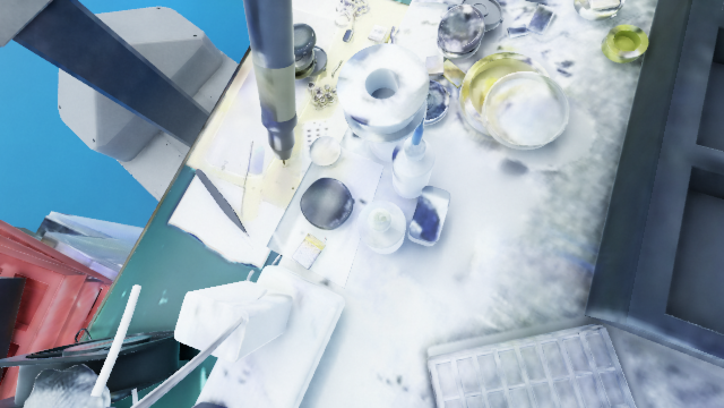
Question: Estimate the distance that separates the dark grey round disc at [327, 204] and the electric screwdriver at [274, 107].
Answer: 11.0 centimetres.

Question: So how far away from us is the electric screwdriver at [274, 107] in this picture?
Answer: 29.7 centimetres.

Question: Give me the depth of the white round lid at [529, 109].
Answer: 27.4 centimetres.

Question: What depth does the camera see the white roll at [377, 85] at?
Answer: 23.4 centimetres.

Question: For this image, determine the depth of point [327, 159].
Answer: 29.6 centimetres.

